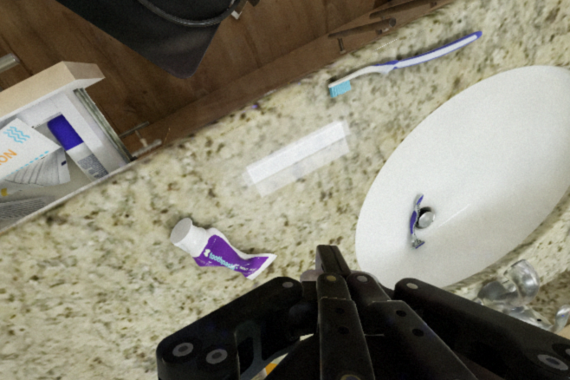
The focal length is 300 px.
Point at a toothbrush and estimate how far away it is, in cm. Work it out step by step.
Position in the image: (335, 89)
Endpoints: (329, 90), (481, 32)
Size in pixels = √((481 - 329)² + (90 - 32)²) = 163 px
Real size ≈ 17.8 cm
Distance from the camera = focal length × real size / size in pixels = 300 × 17.8 / 163 = 32.8 cm
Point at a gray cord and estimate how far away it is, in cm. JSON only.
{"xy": [155, 9], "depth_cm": 31.9}
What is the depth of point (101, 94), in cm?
97.0
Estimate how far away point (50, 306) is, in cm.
34.5
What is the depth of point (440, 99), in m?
0.354
